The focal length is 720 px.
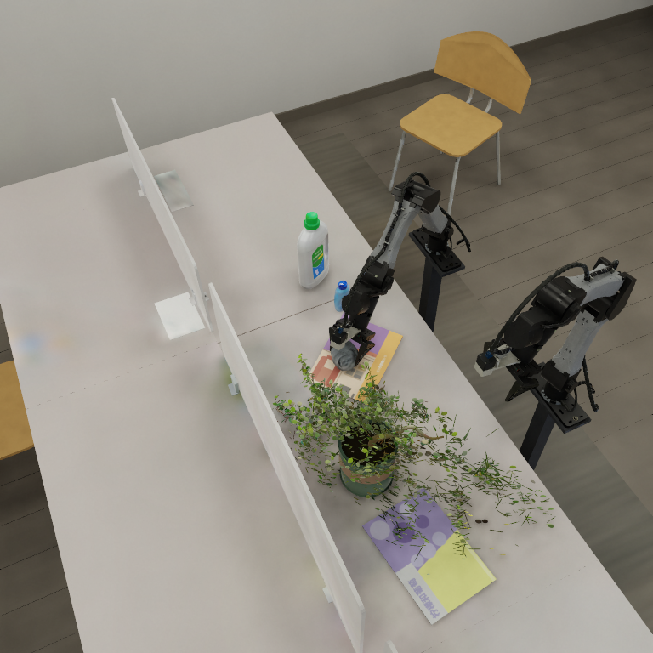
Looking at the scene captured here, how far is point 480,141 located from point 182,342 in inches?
70.73

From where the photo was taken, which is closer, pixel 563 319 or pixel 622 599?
pixel 563 319

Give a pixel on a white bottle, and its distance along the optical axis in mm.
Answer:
(307,247), 2060 mm

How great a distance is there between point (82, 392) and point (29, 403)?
14.2 centimetres

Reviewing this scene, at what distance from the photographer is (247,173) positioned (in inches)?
100.79

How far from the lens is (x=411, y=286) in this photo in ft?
10.43

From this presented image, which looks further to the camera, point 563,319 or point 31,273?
point 31,273

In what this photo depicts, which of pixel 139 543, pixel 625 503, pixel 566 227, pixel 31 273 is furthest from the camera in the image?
pixel 566 227

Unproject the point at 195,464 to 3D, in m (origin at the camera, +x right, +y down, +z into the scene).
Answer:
(-0.334, 0.354, 1.832)

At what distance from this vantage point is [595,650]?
1.53 m

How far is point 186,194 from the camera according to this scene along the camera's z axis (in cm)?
249.0

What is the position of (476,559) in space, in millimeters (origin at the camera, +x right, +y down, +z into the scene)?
(348, 539, 1658)

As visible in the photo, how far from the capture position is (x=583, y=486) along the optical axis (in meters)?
2.56

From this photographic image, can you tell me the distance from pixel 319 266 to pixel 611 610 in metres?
1.19

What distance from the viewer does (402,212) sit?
1.88 meters

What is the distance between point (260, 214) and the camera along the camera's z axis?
242.0cm

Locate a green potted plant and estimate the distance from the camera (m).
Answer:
(366,459), 1.597 m

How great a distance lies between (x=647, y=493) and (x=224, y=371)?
1589 mm

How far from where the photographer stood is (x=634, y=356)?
2.92 metres

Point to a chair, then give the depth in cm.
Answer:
(452, 128), 325.8 cm
